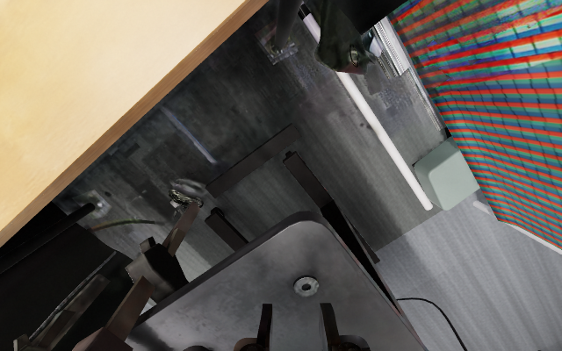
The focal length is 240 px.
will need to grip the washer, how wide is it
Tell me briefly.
Maybe 0.8 inches.
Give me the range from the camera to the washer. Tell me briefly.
Roughly 7.5 inches.
